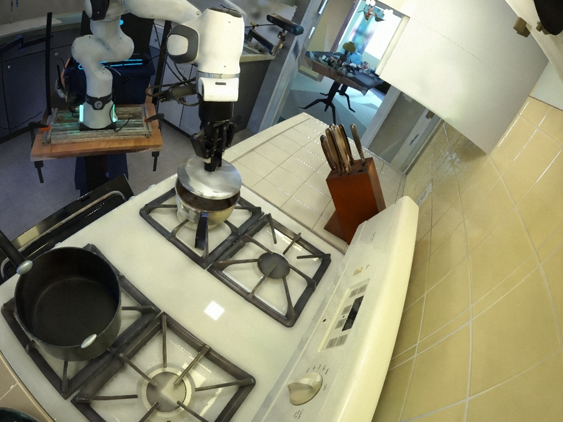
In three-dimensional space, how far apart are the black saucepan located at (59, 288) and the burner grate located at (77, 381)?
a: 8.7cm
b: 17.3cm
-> b
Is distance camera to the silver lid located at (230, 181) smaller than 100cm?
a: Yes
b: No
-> a
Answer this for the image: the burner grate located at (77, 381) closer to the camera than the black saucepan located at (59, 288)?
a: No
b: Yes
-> b
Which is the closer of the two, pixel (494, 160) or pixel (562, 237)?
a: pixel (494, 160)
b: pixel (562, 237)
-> b
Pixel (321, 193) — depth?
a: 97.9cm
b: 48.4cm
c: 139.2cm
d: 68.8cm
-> a
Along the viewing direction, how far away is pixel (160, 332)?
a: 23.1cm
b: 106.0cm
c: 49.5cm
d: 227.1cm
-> c
